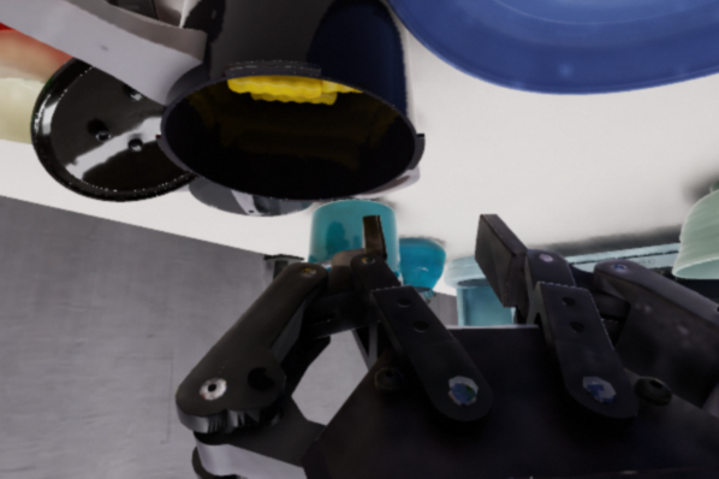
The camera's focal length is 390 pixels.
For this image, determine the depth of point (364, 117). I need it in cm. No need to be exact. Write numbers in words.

twenty-three centimetres

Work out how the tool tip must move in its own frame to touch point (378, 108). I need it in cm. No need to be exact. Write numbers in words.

left: two centimetres, then up: four centimetres, then forward: eight centimetres

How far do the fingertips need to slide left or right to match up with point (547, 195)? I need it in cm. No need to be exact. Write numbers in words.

right: nineteen centimetres

